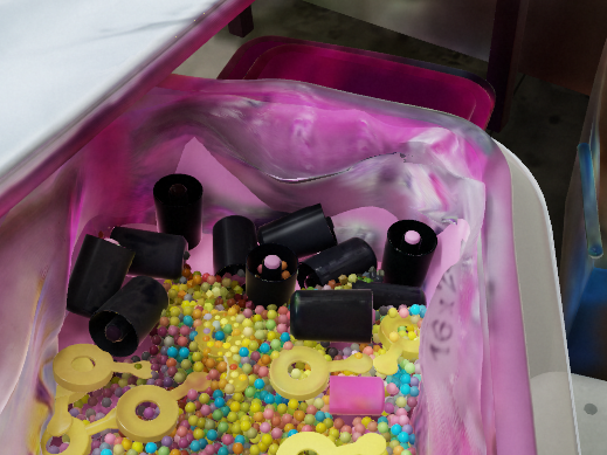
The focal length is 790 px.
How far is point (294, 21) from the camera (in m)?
1.702
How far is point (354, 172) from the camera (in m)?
0.471
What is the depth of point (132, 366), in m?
0.438
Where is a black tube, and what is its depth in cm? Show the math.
Pixel: (316, 317)
Endpoints: (290, 316), (375, 316)
Apparent span = 375 - 290 = 85 px
Physical span ≈ 4.7 cm
Depth = focal length × physical span / apparent span = 790 × 4.7 / 85 = 43.7 cm
